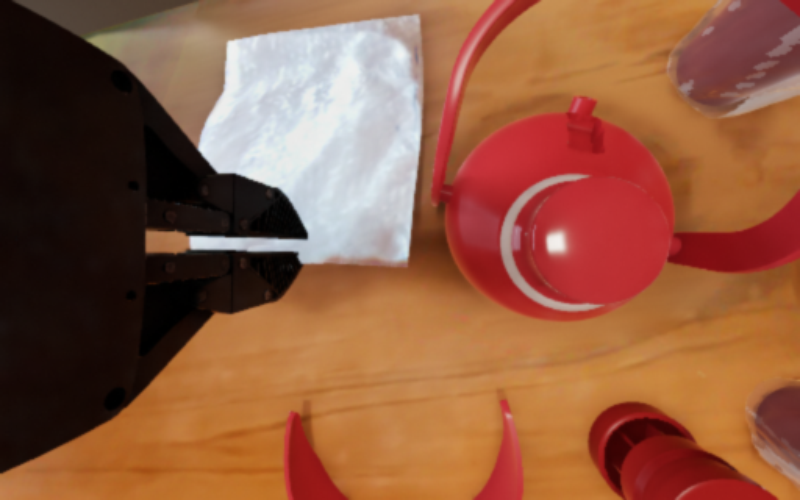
Operator: Homework: given the wrist camera view, must the robot's hand move up or down to point directly at the loose red carrying handle at (300, 478)?
Robot: Down
Operator: How far ahead of the fingertips, in the direction they point, is the loose red carrying handle at (300, 478)?
Robot: 2.3 cm
